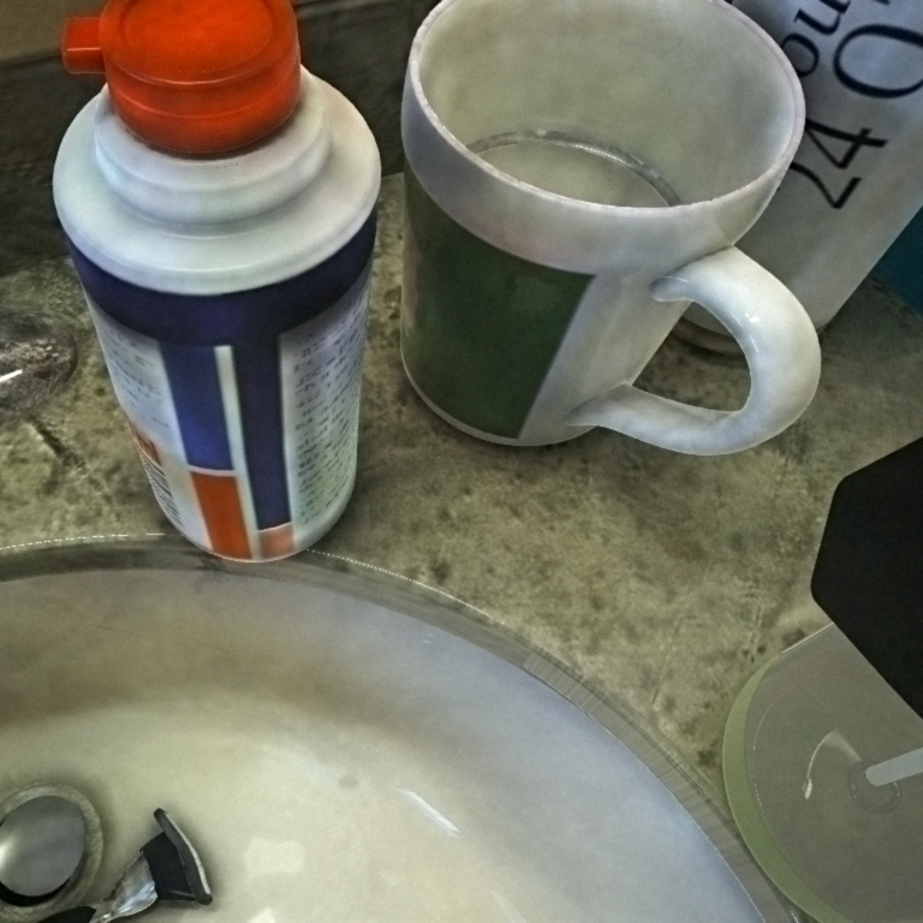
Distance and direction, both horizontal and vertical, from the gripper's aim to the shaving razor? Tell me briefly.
Shift 7.2 cm to the left and 24.6 cm down.
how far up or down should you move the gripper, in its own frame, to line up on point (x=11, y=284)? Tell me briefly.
Go 3.4 cm down.
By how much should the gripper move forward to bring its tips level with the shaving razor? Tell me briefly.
Around 18.0 cm forward.
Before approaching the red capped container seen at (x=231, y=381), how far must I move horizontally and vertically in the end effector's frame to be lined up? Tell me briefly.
You'd move 2.6 cm to the left and 2.2 cm down.
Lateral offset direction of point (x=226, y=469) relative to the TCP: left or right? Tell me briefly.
I'd say left.
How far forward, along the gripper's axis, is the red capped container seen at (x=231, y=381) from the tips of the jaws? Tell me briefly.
10.1 cm ahead.
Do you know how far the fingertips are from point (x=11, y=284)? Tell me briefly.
Close to 27.2 cm.
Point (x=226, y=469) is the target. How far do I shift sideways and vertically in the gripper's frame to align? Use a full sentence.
It's 3.1 cm to the left and 5.1 cm down in the gripper's frame.
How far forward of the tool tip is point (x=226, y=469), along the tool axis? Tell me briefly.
Around 12.2 cm to go.
